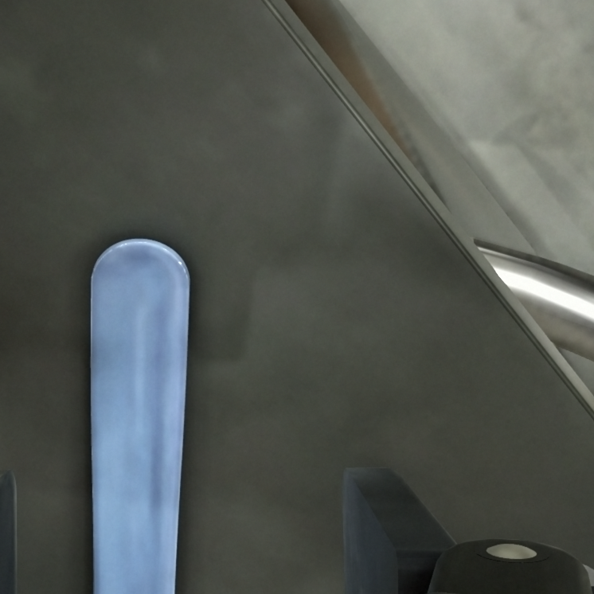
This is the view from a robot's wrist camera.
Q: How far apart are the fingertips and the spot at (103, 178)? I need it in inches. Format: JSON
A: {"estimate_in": 2.4}
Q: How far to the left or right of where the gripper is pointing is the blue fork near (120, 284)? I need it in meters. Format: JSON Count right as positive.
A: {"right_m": -0.012}
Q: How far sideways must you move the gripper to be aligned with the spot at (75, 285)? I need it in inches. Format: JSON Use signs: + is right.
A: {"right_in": -0.8}
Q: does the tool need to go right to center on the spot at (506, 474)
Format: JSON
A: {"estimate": true}
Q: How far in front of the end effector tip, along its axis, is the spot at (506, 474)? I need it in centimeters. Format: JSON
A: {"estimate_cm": 5.8}
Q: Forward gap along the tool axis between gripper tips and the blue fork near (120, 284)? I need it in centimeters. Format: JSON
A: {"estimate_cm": 3.8}
